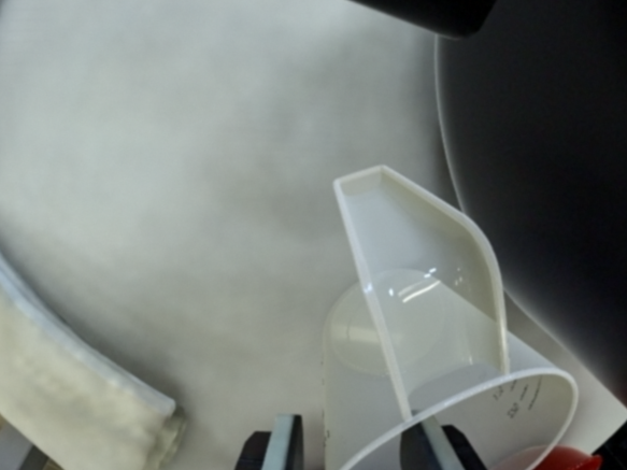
Horizontally, the white cloth at [63, 421] is offset from the gripper to the left.
For the fingers to line up with the point at [57, 205], the hand should shift 13.3cm left.
Taken left-right from the claw, the point at [0, 57] is located 17.3cm left.
For alignment with the point at [216, 441], the direction of travel is left.
In the gripper frame, the vertical correction needed to align with the white cloth at [63, 421] is 5.6cm down.
From the lens, the white cloth at [63, 421] is about 11.4cm away.
